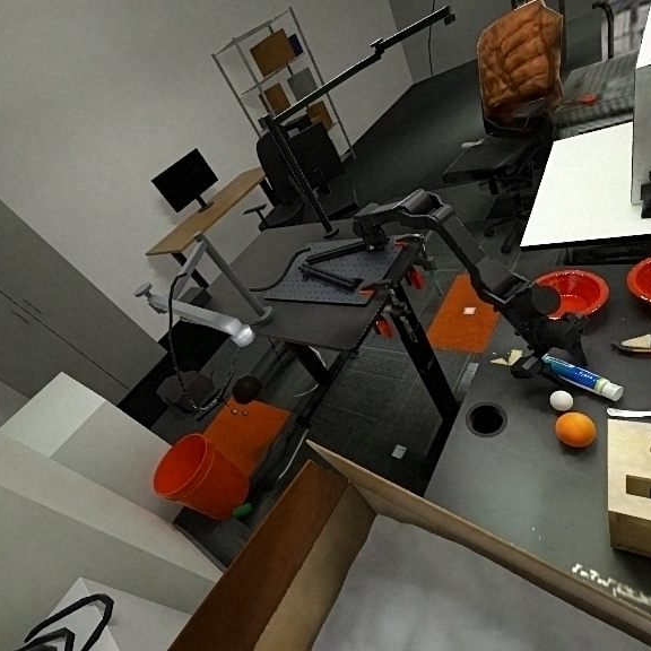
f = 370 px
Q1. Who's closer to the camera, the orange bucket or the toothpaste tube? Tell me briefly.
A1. Going with the toothpaste tube.

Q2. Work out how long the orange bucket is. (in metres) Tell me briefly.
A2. My estimate is 0.47 metres.

